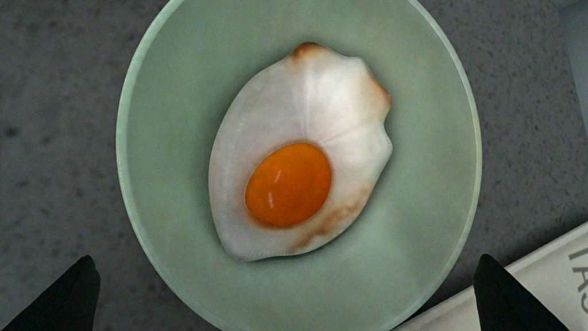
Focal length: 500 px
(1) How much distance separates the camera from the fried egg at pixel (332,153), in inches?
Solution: 8.3 inches.
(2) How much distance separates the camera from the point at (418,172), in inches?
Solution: 8.3 inches.
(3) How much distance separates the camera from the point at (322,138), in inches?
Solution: 8.3 inches.
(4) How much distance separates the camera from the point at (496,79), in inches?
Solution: 11.3 inches.
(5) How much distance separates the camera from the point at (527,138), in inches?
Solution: 11.6 inches.
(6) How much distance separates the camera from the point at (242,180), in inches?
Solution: 7.9 inches.
